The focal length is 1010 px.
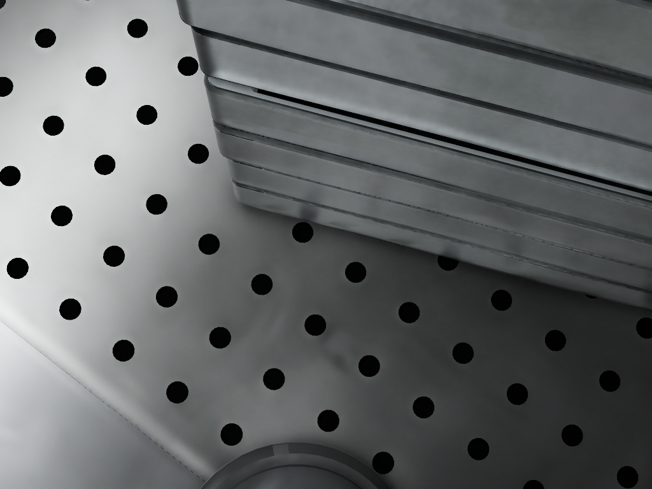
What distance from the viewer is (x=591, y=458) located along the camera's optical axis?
520 millimetres

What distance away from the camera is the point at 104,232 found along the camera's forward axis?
52.8 cm

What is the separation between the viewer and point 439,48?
290mm

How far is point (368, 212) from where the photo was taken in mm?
481

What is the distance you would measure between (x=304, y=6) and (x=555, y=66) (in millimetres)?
73

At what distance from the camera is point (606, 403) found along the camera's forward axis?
526 mm

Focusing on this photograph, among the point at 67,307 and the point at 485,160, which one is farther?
the point at 67,307

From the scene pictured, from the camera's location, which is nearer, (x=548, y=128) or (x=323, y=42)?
(x=323, y=42)

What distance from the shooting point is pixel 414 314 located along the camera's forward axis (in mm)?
531

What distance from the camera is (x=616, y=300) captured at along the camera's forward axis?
52.9 cm

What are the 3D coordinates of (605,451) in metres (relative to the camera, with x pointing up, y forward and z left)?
(-0.107, 0.521, -0.144)

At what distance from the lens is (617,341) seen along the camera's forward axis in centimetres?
53.2

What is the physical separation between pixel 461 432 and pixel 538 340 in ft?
0.21

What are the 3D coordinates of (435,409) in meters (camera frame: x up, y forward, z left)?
(-0.085, 0.520, -0.057)

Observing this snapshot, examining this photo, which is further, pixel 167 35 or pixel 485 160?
pixel 167 35

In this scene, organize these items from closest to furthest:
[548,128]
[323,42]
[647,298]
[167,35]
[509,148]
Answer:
[323,42] < [548,128] < [509,148] < [647,298] < [167,35]

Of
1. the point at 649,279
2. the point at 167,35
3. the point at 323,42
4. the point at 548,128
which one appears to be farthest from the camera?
the point at 167,35

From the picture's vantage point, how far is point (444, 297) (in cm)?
53.1

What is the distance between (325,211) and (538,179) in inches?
5.96

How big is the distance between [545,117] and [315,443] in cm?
24.5

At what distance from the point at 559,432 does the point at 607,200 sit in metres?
0.19

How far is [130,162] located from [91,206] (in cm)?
3.1

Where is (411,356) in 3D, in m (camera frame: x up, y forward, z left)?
(-0.058, 0.524, -0.044)
